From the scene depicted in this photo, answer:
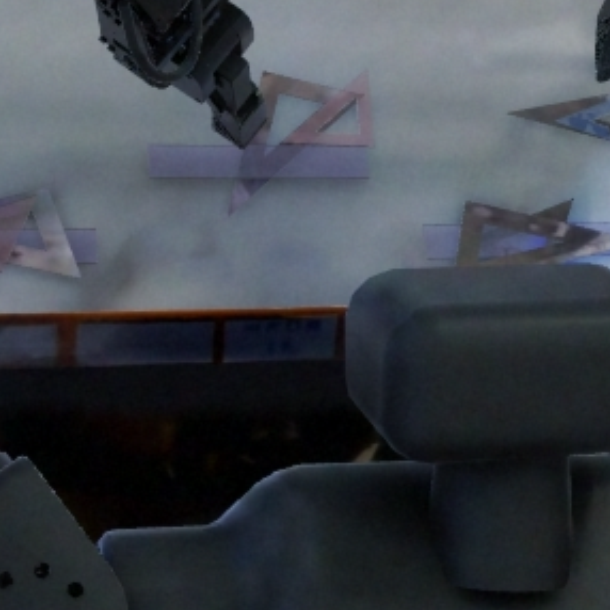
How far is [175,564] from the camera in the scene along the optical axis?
1086mm

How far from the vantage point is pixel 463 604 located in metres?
1.069

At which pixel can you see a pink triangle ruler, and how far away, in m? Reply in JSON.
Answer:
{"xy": [365, 124], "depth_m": 1.657}

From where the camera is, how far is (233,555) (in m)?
1.091

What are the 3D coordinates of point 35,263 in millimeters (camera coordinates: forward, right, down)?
(1554, -186, -29)

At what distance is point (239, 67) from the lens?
1.428m

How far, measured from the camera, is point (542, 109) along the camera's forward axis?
1.689 metres

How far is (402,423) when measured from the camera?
103.9 centimetres

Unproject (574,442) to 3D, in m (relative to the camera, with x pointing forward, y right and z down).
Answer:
(1.056, 0.127, 0.065)

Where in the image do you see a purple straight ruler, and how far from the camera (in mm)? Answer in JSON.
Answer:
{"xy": [286, 169], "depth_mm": 1625}

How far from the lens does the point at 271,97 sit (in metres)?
1.658

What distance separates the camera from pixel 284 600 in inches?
41.95
